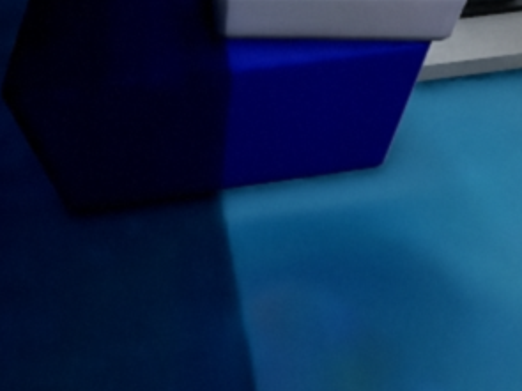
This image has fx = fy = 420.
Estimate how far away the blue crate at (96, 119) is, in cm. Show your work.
Real size ≈ 42.3 cm
Edge pixels: (2, 97), (428, 50)
Size in pixels = √((428 - 2)² + (97 - 50)²) = 429 px
Depth = focal length · real size / size in pixels = 420 · 42.3 / 429 = 41.4 cm
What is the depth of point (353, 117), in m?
0.480
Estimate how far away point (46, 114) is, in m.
0.415
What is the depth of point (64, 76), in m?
0.411
